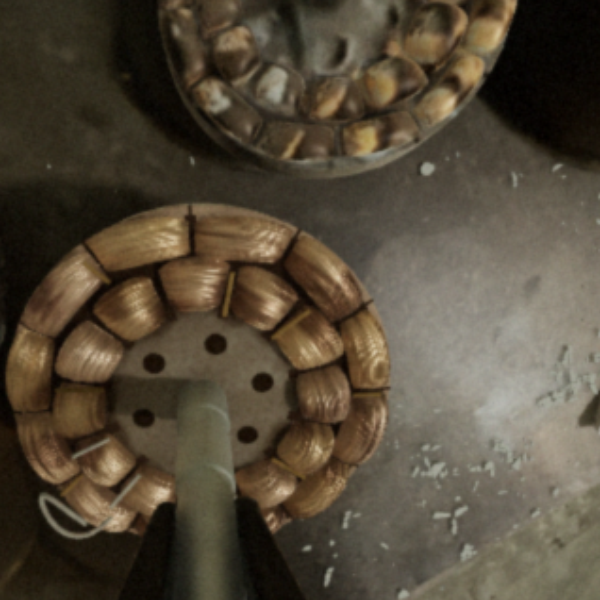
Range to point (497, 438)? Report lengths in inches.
The photo places point (497, 438) at a depth of 10.2 inches.
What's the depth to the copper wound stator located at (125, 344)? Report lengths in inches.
The distance from the camera to the copper wound stator located at (125, 344) is 4.6 inches.
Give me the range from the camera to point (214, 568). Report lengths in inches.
Point (214, 568) lies at roughly 2.7 inches from the camera.
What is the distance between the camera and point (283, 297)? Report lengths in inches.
In camera coordinates, point (283, 297) has a depth of 4.8 inches.
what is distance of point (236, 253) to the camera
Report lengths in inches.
Point (236, 253) sits 4.4 inches from the camera.
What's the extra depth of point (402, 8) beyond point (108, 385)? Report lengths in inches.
The offset in depth of point (402, 8) relative to point (108, 385) is 1.7 inches.
